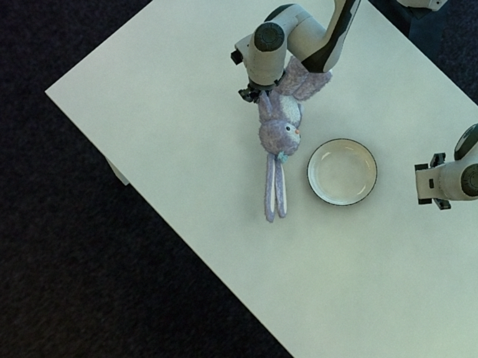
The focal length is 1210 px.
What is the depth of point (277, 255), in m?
3.078
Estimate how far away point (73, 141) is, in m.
3.953
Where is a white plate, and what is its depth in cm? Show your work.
Location: (344, 169)
Edges: (318, 147), (366, 196)
Apparent span = sqrt((366 - 318)^2 + (196 - 147)^2) = 69 px
Real span ≈ 17.8 cm
Distance = focal length * real span / apparent span = 1210 * 17.8 / 69 = 312.1 cm
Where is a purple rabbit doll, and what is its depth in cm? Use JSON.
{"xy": [276, 138], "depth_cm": 301.4}
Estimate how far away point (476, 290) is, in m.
3.052
